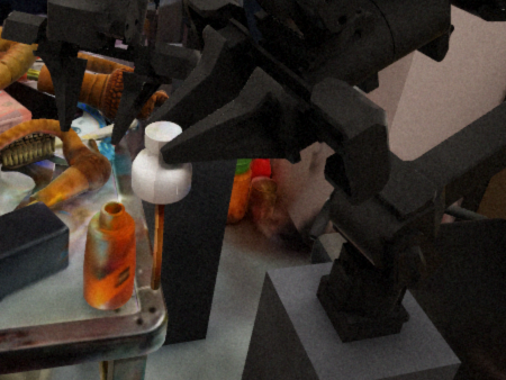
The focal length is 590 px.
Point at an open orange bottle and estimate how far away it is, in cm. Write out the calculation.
Pixel: (105, 250)
Edge pixels: (107, 310), (112, 201)
Apparent size = sqrt((112 - 107)**2 + (310 - 201)**2) = 109 px
Physical size ~ 10.2 cm
Distance from the camera = focal length * physical size / apparent size = 590 * 10.2 / 109 = 55.2 cm
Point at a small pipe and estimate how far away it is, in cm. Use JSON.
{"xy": [82, 174], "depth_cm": 65.7}
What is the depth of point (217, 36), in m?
0.37
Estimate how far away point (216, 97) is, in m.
0.38
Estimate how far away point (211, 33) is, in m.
0.37
